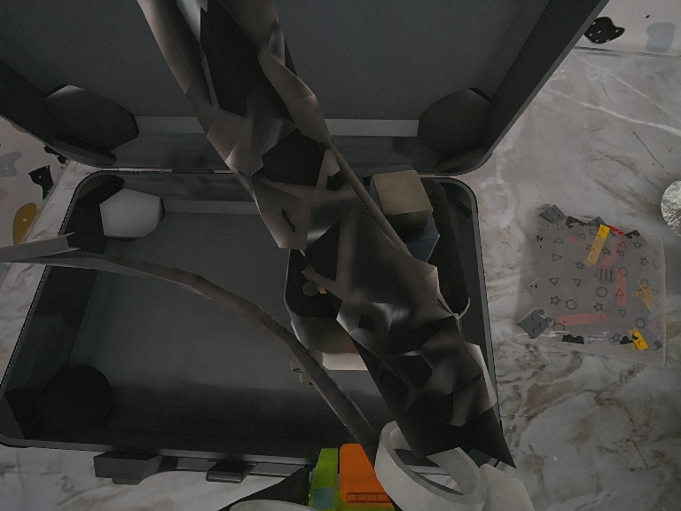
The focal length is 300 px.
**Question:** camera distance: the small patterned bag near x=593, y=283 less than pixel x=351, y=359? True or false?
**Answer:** false

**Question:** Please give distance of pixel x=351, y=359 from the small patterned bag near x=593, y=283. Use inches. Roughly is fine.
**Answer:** about 11 inches

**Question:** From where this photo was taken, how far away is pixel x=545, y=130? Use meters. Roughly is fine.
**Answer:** about 0.33 meters

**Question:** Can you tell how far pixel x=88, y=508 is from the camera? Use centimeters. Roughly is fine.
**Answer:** about 23 centimeters

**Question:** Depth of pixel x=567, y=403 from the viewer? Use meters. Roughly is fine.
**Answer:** about 0.24 meters

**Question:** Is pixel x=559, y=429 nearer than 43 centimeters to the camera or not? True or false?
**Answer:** true

